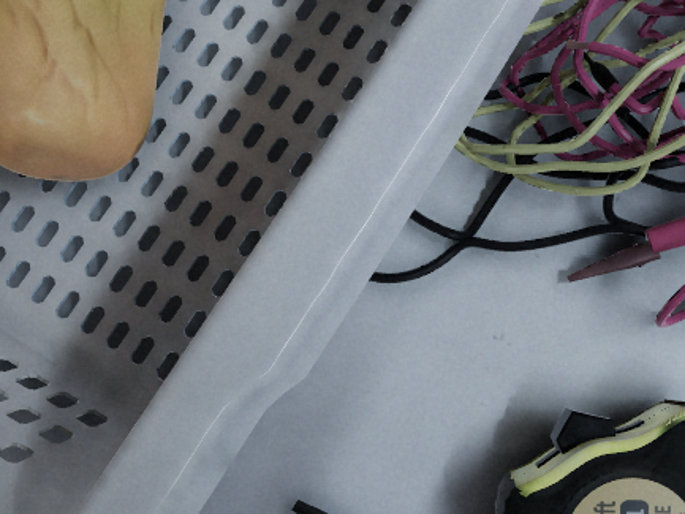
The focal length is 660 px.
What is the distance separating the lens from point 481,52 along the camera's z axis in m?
0.13

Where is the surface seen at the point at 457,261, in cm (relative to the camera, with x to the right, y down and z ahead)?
(4.1, 0.2, 22.7)

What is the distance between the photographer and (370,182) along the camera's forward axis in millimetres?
124

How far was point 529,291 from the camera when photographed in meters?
0.22

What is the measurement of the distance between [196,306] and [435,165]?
0.391ft

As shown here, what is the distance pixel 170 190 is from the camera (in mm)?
239

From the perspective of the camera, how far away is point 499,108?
230 mm

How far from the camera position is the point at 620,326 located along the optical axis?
0.21m

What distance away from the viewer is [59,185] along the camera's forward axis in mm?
246

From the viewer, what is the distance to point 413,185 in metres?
0.13

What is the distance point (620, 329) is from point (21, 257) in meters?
0.20

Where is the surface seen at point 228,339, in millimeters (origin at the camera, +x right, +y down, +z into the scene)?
(-19, 15, 124)

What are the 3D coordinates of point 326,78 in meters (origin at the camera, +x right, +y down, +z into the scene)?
(-0.003, -0.063, 0.247)

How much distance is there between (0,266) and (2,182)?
0.03 meters

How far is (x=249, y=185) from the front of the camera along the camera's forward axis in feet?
0.81

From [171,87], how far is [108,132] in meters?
0.04

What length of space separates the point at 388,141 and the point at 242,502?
0.490ft
